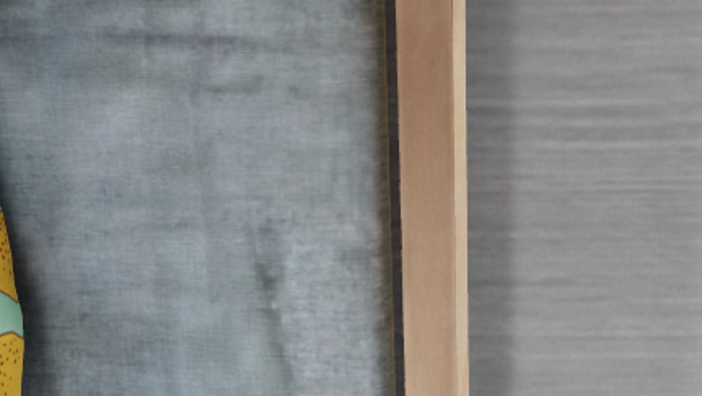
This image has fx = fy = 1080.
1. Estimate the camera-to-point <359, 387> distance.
22.7 cm.
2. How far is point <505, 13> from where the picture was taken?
28.8 cm.
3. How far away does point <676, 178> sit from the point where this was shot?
29.0 cm.
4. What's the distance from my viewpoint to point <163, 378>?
23.7 cm.
